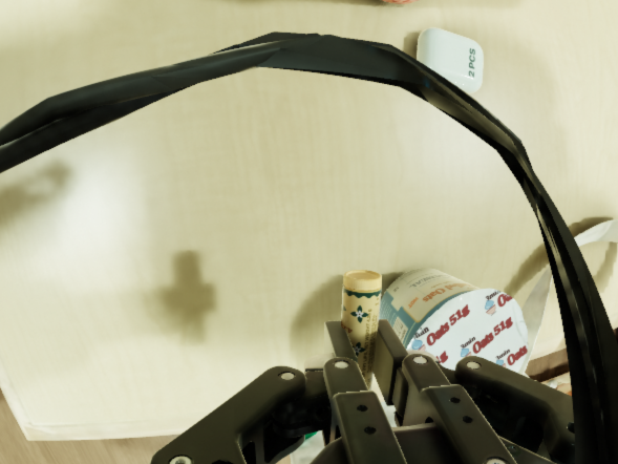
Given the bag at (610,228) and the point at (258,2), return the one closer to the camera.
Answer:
the point at (258,2)
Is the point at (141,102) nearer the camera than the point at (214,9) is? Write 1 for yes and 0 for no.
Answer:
1
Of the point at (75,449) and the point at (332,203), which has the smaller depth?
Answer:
the point at (332,203)
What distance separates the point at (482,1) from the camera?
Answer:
10.1 inches
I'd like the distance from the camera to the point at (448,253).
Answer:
11.5 inches
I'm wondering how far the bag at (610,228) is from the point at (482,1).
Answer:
9.5 inches
